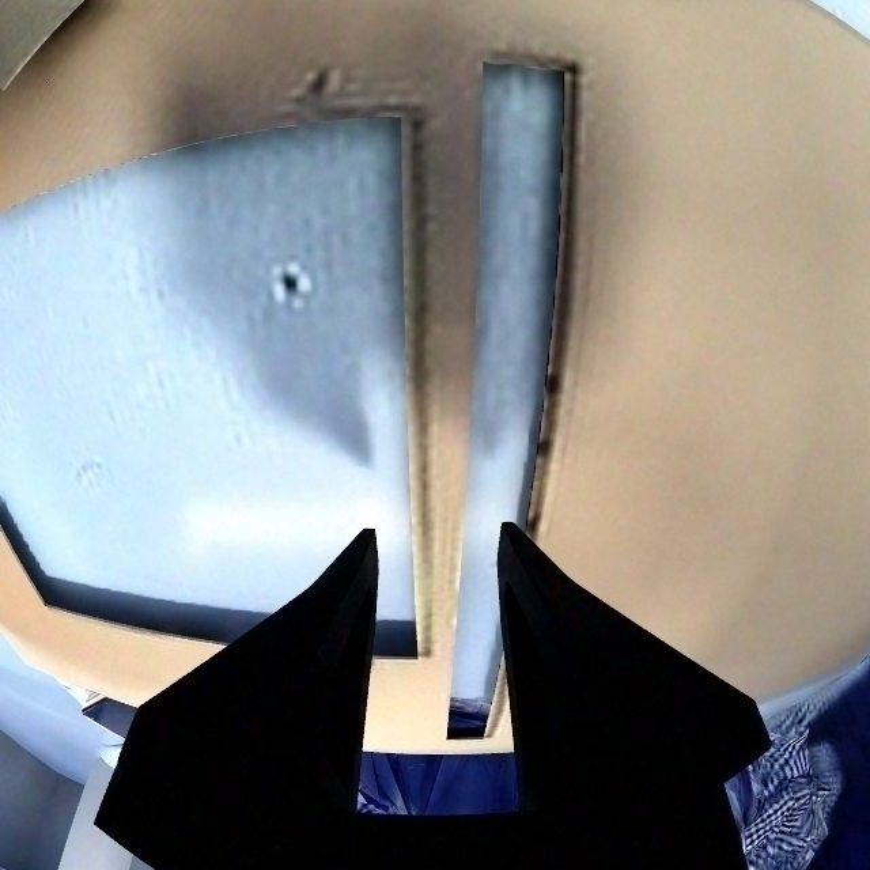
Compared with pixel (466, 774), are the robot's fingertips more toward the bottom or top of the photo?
top
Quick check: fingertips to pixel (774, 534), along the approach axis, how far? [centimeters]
1.4 cm
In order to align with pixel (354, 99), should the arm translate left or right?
left
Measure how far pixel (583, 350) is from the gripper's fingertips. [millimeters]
61 mm
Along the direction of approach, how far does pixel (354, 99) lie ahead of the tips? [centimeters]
1.9 cm
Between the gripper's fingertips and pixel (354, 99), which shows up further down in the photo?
the gripper's fingertips
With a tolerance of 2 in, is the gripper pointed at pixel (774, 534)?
no
